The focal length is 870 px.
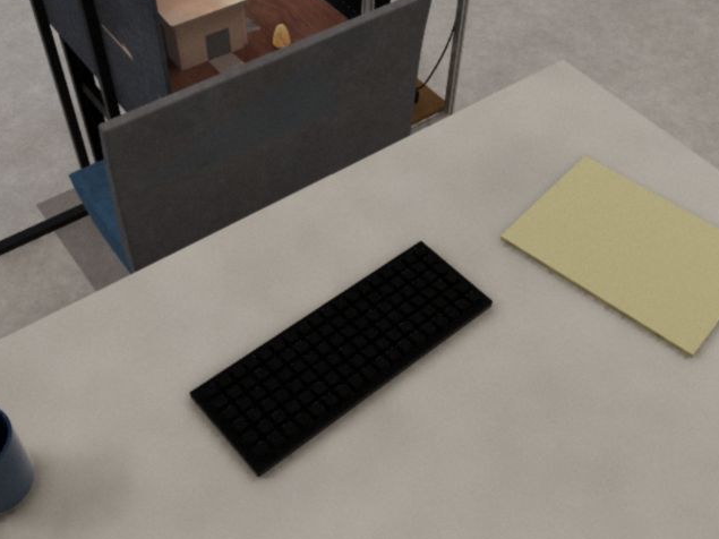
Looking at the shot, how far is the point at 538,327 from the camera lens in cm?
107.0

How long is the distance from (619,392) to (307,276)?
40.3cm

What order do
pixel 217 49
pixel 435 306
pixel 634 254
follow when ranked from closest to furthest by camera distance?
pixel 435 306 → pixel 634 254 → pixel 217 49

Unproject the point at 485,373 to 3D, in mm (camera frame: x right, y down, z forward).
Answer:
(147, 121, 1026)

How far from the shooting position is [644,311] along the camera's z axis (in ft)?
3.544

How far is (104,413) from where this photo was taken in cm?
97.8

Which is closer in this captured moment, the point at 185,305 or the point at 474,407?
the point at 474,407

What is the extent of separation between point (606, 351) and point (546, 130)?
1.296ft

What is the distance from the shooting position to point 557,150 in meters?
1.275

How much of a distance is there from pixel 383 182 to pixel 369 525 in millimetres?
501

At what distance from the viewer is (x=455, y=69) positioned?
6.839ft

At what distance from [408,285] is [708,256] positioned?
0.401m

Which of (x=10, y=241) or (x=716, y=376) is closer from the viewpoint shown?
(x=716, y=376)

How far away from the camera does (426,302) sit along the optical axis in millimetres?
1068

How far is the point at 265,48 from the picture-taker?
1.532 metres

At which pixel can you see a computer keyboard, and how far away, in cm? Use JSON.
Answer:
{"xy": [257, 425], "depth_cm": 95.1}

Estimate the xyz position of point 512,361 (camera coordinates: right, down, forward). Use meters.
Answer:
(0.181, 0.109, 1.037)

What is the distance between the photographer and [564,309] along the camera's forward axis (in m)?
1.089
